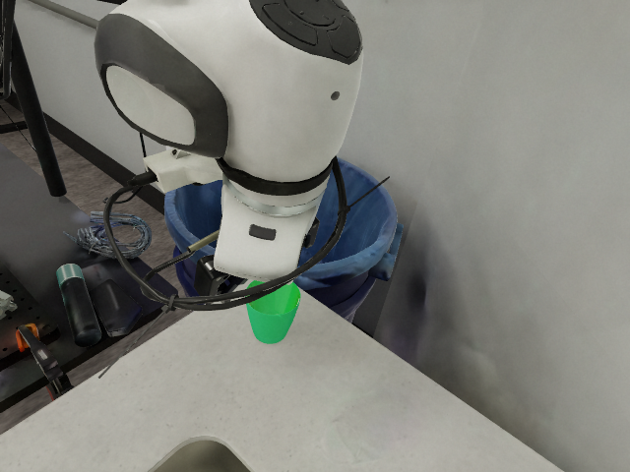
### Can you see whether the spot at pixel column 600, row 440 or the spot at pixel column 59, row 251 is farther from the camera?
The spot at pixel column 59, row 251.

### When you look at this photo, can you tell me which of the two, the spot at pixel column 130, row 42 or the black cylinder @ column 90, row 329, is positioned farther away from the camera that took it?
The black cylinder @ column 90, row 329.

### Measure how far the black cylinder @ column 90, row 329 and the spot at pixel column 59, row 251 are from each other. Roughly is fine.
24 centimeters.

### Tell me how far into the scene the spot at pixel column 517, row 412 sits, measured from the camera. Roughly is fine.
71 centimeters.

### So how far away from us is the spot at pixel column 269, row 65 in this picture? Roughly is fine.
21 centimeters.

